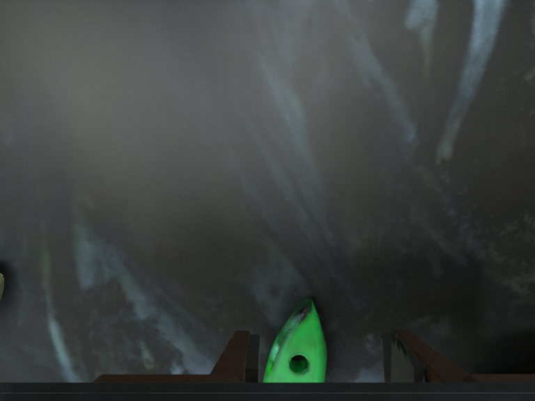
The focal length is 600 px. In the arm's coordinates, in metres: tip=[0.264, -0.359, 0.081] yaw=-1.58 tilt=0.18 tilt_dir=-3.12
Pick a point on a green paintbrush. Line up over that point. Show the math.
Green paintbrush: at (286, 346)
Where the gripper would land: (309, 314)
Offset right in the picture ≈ -0.009 m
Offset up in the picture ≈ -0.013 m
Picture right, in the arm's axes = (cos(yaw), sin(yaw)) = (cos(-1.58), sin(-1.58)) = (-0.009, -1.000)
Picture up, in the arm's axes = (-sin(yaw), cos(yaw)) = (1.000, -0.009)
Move = offset right * picture right + offset up * picture up = -0.009 * (-0.009, -1.000) + (-0.013) * (1.000, -0.009) = (-0.013, 0.009) m
Goal = tip + move = (0.264, -0.359) + (-0.013, 0.009) = (0.251, -0.350) m
Length of the move = sqrt((-0.013)^2 + 0.009^2) = 0.016 m
Lined up before moving (within 0.02 m)? 0.016 < 0.02, so yes
